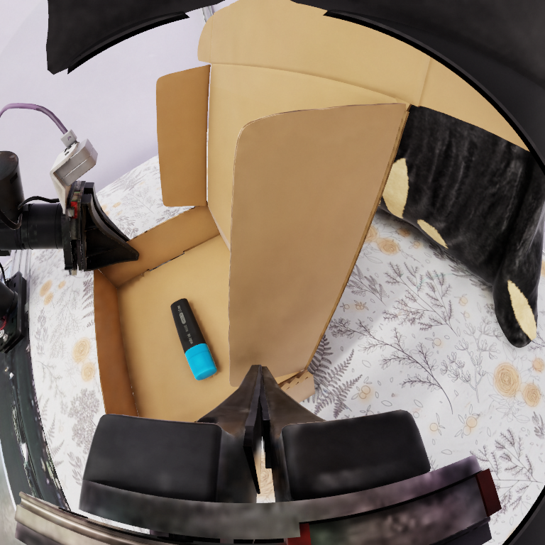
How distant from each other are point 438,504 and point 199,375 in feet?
0.843

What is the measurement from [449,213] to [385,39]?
226 millimetres

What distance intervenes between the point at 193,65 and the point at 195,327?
0.751 m

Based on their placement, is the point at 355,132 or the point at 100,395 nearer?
the point at 355,132

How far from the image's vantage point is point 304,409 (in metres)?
0.082

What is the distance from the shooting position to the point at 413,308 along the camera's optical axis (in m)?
0.277

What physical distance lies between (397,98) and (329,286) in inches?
3.46

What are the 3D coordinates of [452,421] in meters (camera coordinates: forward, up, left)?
(0.194, -0.141, -0.170)

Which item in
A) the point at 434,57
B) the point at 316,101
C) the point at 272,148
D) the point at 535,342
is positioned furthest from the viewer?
the point at 535,342

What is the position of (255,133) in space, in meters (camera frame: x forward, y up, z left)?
(0.064, 0.035, 0.004)

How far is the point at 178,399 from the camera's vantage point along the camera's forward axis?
25.4 cm

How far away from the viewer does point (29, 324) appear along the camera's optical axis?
35.6cm

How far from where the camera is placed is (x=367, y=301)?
0.293m

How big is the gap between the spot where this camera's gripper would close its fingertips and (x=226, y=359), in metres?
0.149

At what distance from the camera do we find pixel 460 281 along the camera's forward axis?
28.4 centimetres

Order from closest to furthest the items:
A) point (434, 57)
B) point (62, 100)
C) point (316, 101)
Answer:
1. point (434, 57)
2. point (316, 101)
3. point (62, 100)

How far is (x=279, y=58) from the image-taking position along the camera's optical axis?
0.128 meters

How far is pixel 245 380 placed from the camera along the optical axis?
113mm

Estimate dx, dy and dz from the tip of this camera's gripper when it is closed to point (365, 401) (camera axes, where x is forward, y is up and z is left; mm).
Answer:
(87, -73, -94)

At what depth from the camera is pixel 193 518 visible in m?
0.022

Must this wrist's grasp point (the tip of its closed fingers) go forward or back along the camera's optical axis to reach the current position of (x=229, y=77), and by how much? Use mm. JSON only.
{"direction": "forward", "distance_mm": 56}

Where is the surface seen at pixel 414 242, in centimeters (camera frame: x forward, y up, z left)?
(33.4, 4.1, -19.0)

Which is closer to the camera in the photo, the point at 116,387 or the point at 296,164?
the point at 296,164

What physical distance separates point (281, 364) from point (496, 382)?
0.235m

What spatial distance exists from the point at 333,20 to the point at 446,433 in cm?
31.3

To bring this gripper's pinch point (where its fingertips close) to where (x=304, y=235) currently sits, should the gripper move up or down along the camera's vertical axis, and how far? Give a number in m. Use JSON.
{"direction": "up", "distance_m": 0.061}

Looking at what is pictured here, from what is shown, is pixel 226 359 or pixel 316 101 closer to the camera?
pixel 316 101
